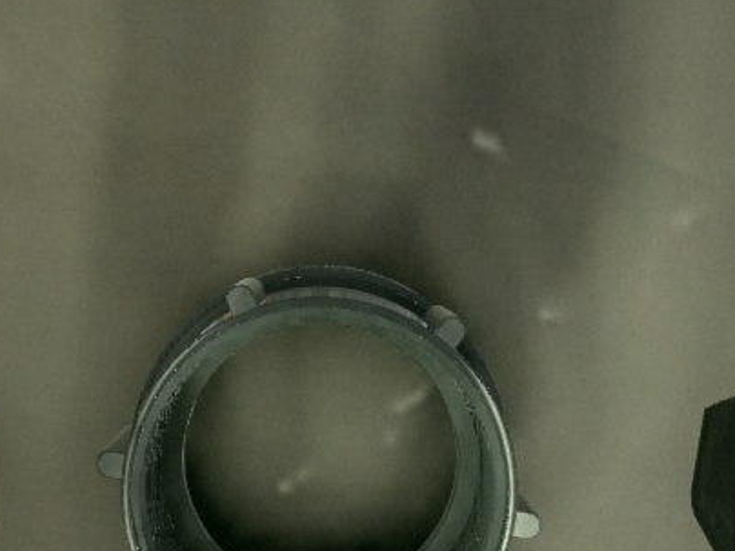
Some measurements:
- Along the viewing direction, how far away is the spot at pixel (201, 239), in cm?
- 14.5 cm
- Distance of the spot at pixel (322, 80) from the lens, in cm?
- 14.4 cm
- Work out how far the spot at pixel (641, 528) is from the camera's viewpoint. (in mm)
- 150 mm
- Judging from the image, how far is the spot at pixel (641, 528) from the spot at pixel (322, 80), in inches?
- 3.5 in
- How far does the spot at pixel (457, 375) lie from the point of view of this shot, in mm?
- 116 mm
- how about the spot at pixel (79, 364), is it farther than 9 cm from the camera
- yes
